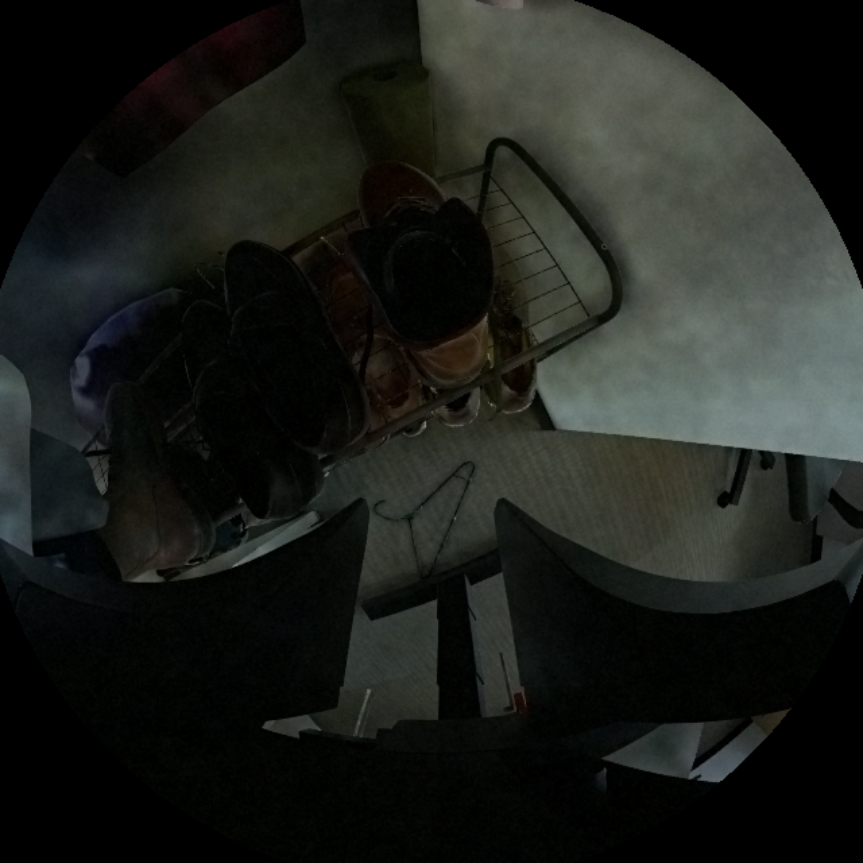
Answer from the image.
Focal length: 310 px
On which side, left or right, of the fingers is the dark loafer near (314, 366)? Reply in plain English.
To reach the dark loafer near (314, 366), the hand has to go left.
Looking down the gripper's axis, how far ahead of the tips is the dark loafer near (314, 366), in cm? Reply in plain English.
The along-axis distance from the fingertips to the dark loafer near (314, 366) works out to 16 cm.
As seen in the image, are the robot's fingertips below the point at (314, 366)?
Yes.
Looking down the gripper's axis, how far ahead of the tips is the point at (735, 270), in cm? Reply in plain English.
Looking down the gripper's axis, the fingertips are behind the point at (735, 270) by 11 cm.
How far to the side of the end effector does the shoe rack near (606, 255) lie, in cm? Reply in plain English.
The lateral shift required before the jaws line up with the shoe rack near (606, 255) is 18 cm right.
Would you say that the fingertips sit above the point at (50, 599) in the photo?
Yes.
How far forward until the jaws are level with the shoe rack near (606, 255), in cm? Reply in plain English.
The shoe rack near (606, 255) lies ahead of the gripper tips, along the gripper axis, by 24 cm.
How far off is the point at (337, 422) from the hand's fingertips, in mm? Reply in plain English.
The Euclidean distance from the gripper fingertips to the point at (337, 422) is 168 mm.
